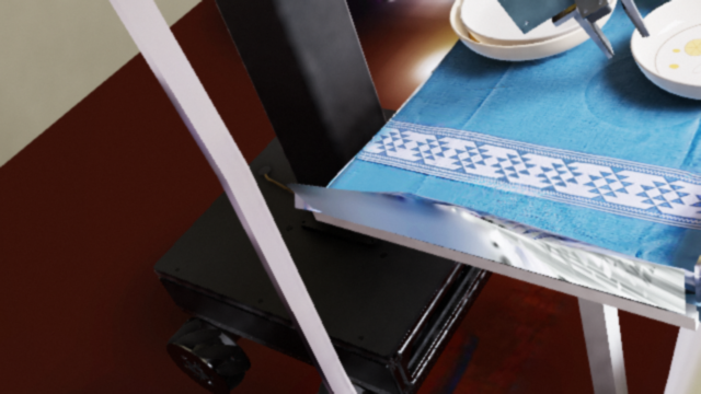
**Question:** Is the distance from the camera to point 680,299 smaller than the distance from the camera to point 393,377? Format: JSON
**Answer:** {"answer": true}

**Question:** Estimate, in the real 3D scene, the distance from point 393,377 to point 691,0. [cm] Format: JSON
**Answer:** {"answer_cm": 69.1}

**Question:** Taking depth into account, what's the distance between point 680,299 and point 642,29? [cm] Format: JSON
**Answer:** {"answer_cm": 31.6}

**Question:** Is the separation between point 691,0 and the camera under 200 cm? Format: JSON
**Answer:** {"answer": true}

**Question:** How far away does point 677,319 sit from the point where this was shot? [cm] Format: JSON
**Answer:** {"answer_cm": 64.9}

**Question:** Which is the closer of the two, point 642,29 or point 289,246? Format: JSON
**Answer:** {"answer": "point 642,29"}

